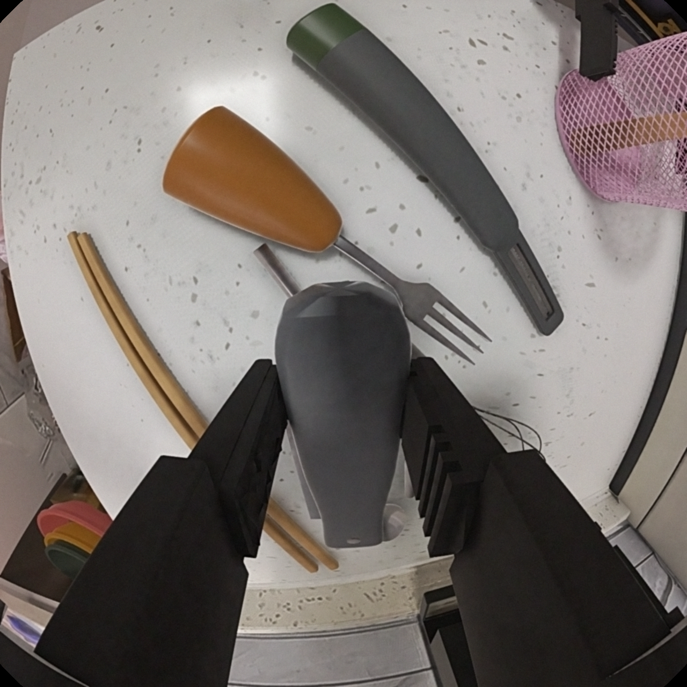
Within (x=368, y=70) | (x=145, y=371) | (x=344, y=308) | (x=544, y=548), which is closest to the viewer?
(x=544, y=548)

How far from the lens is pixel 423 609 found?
0.164 metres

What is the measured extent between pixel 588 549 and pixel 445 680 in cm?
22.1

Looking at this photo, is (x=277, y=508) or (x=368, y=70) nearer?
(x=368, y=70)

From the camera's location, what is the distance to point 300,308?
0.169 ft

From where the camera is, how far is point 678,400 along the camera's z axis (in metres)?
0.154

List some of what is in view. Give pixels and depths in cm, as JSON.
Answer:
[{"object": "wooden chopstick", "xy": [160, 367], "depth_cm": 12.1}, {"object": "fork", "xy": [283, 205], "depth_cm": 9.0}, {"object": "grey utensil", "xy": [337, 407], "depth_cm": 6.2}, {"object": "thin metal tube", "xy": [284, 279], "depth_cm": 11.1}, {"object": "pink mesh utensil cup", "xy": [602, 171], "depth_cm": 9.9}, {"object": "grey peeler", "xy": [359, 56], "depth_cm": 7.7}]

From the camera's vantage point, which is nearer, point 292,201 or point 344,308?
point 344,308

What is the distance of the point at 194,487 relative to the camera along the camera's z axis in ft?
0.089

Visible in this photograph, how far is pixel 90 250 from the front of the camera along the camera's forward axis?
0.100 meters

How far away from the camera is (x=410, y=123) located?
9.0 centimetres

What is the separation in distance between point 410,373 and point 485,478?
3.1cm

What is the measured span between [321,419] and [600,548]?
0.174 ft

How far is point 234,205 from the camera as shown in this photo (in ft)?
0.286

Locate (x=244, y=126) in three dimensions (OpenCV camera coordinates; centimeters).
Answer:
(-3.0, -6.6, 8.0)

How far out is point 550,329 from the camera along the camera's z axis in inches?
5.44

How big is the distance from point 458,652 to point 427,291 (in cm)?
20.0

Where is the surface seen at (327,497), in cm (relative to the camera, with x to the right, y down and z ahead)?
(-0.4, 4.1, 8.0)
